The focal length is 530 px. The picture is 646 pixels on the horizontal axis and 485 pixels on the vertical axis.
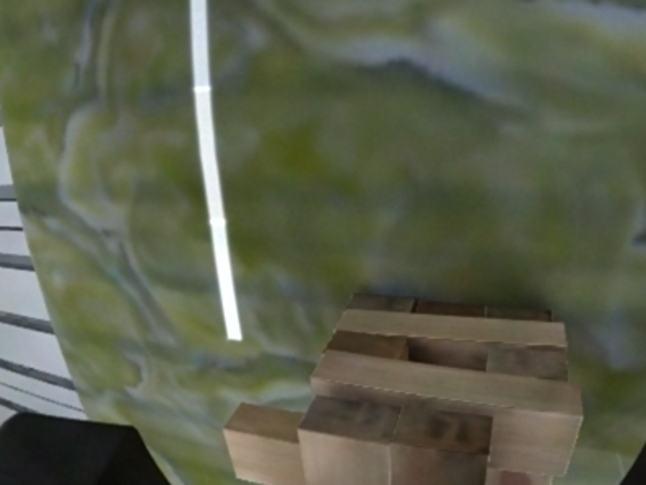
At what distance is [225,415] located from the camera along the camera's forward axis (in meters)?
0.250

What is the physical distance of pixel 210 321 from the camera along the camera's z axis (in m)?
0.228

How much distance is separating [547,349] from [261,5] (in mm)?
147

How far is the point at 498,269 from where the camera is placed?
174 millimetres

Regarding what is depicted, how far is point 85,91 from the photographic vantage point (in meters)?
0.207

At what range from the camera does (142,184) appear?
0.214 metres

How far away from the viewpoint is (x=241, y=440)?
0.533 feet

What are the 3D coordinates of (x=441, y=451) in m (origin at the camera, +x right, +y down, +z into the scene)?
(0.027, 0.049, 0.115)

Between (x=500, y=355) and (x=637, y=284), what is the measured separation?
0.195 ft

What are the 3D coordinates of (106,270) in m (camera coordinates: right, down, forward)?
(-0.105, 0.012, 0.240)

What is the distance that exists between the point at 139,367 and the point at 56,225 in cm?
8.3

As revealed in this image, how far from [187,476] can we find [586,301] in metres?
0.240

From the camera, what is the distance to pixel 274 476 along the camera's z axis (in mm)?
165

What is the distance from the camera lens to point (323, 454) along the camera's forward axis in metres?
0.127

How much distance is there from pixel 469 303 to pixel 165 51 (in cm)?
14.9

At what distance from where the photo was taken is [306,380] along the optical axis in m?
0.222

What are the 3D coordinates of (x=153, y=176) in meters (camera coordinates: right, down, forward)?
(-0.070, -0.027, 0.210)
